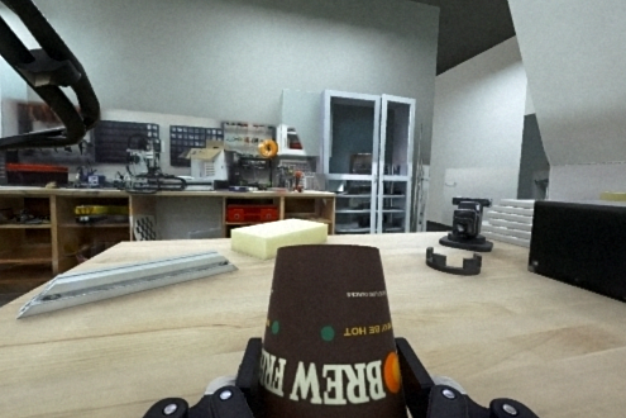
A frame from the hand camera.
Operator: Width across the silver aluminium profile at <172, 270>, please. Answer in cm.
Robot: Approx. 4.8 centimeters.
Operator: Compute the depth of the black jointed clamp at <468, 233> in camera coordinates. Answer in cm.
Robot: Approx. 69.4 centimeters.
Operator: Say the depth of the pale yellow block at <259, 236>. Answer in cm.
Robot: Approx. 58.2 centimeters.
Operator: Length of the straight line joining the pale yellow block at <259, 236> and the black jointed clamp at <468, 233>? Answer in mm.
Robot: Approx. 554 millimeters.
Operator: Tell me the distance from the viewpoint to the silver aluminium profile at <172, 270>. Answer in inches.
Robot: Approx. 17.1 inches.
